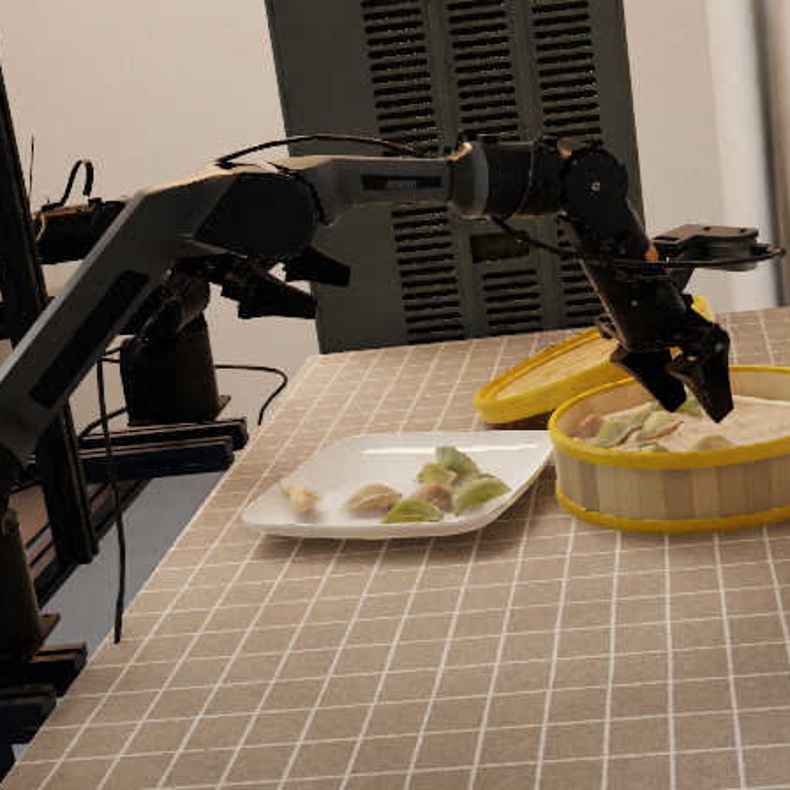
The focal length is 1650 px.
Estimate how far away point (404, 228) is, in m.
2.120
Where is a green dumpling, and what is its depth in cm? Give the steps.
Position in the image: (475, 496)
Opposite edges: (451, 502), (499, 479)
Size in pixels = sqrt((499 - 451)^2 + (502 - 479)^2) = 53 px
Actual size ≈ 4.8 cm
Depth = focal length * actual size / size in pixels = 1650 * 4.8 / 53 = 149.4 cm
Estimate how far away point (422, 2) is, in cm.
202.1
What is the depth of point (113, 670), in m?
1.208
